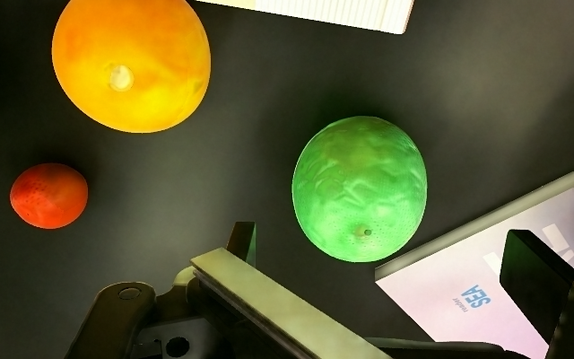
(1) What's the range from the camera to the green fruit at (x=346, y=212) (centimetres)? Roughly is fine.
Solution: 22
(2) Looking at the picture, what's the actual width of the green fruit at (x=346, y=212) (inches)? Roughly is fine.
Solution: 3
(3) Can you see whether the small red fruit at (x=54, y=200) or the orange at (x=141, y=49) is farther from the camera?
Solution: small red fruit
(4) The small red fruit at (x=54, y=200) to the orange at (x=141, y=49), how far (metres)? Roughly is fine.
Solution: 0.13
